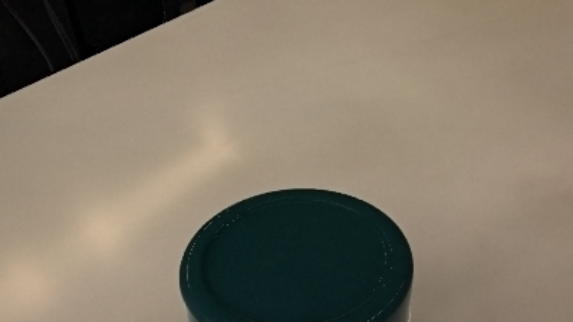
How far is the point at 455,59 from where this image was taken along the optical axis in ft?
2.041

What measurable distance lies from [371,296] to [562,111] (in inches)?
14.29

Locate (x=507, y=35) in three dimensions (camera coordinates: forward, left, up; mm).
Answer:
(664, -235, 133)

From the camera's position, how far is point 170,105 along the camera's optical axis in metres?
0.576

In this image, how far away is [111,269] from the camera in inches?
15.80

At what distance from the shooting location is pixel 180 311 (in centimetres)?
36.7

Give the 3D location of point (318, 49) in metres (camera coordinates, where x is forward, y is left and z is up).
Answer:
(0.659, -0.034, 0.114)

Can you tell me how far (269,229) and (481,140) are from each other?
0.903ft

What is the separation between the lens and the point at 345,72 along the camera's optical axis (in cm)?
61.2

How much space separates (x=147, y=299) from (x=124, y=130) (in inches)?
8.11

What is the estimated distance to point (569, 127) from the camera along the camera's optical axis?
0.507 meters

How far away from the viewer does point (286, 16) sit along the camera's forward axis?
29.08 inches

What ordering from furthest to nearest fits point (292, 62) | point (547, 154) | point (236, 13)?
point (236, 13) → point (292, 62) → point (547, 154)

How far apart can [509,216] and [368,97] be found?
19.4cm

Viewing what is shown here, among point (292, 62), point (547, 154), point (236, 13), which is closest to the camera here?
point (547, 154)

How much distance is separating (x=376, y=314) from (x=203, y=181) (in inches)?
10.30

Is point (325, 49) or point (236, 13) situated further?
point (236, 13)

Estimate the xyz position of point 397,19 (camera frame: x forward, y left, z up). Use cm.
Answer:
(71.5, -12.6, 15.9)

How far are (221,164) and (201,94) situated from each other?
0.121 meters

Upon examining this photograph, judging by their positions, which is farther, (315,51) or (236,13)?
(236,13)

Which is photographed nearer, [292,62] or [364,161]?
[364,161]

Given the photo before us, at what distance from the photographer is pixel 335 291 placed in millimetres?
248

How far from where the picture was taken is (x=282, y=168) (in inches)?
18.98
